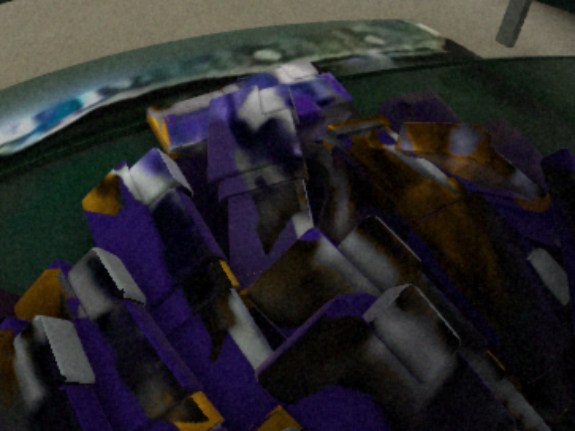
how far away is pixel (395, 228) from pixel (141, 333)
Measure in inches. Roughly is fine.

~4 in

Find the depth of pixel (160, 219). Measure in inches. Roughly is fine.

~6 in

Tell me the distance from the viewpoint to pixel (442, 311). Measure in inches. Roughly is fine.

~4 in

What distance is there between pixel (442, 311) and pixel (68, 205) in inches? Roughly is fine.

~7 in

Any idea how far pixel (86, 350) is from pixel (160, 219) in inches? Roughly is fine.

~2 in

